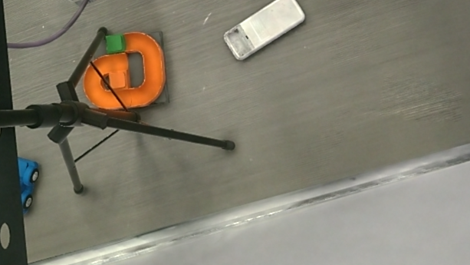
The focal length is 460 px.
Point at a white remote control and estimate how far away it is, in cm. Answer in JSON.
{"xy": [253, 38], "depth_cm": 76.8}
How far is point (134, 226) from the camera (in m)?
0.791
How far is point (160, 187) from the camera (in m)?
0.790
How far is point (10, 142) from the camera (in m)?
0.437
